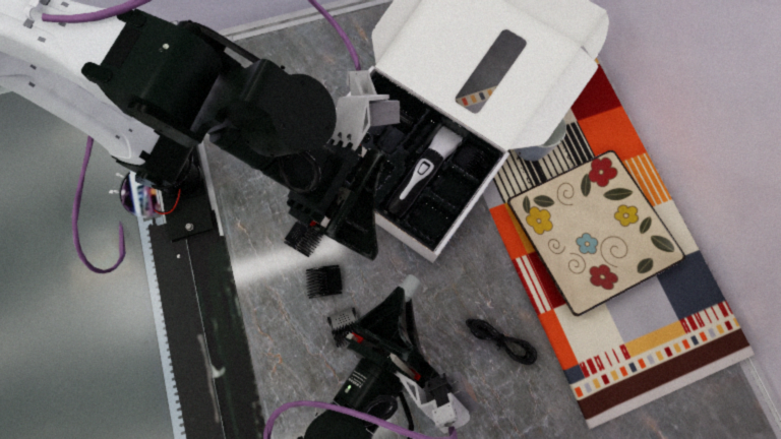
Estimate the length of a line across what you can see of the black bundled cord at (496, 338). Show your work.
Actual span ≈ 11.6 cm
Edges: (465, 323), (536, 359)
Span in the image = √((536 - 465)² + (359 - 323)²) = 80 px
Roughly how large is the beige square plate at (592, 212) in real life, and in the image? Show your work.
Actual span ≈ 20.9 cm
Edges: (562, 171), (631, 288)
Span in the image = √((631 - 562)² + (288 - 171)²) = 136 px
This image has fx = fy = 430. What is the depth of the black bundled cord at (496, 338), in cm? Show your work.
Depth = focal length × actual span / span in the image = 430 × 11.6 / 80 = 62.4 cm
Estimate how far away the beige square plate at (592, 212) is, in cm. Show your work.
Depth = focal length × actual span / span in the image = 430 × 20.9 / 136 = 66.1 cm
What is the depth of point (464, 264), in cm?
69.6
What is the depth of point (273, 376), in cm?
64.6
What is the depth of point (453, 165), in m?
0.685
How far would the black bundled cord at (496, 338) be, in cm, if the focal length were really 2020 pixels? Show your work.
Depth = focal length × actual span / span in the image = 2020 × 11.6 / 80 = 292.9 cm
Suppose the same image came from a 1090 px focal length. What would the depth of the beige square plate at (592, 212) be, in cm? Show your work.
Depth = focal length × actual span / span in the image = 1090 × 20.9 / 136 = 167.5 cm
